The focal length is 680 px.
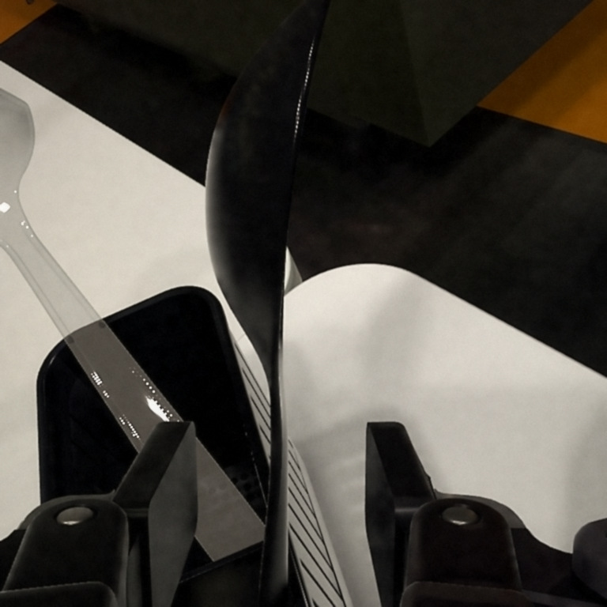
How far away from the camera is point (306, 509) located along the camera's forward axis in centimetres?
23.5

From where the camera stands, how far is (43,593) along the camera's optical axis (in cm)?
6.2

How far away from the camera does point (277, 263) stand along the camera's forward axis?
0.335 feet

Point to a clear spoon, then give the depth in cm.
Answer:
[139,405], 21.5 cm

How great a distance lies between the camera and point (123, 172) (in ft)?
1.594

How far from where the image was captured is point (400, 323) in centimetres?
32.8

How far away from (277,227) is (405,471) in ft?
0.136

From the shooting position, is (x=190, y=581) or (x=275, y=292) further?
(x=190, y=581)

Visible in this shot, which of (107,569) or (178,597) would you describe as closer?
(107,569)

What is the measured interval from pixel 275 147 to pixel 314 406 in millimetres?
225

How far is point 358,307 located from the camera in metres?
0.341

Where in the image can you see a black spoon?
(250, 241)

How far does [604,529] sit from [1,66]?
71.9 cm

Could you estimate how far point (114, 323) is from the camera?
0.729ft

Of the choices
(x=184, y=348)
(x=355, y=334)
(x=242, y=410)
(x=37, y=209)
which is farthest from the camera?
(x=37, y=209)

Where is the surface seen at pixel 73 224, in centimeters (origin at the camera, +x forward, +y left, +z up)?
(46.4, 15.6, 5.3)

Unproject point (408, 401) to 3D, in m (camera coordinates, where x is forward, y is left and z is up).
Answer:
(0.301, -0.046, -0.043)

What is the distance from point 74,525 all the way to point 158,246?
352mm

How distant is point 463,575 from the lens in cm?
7.1
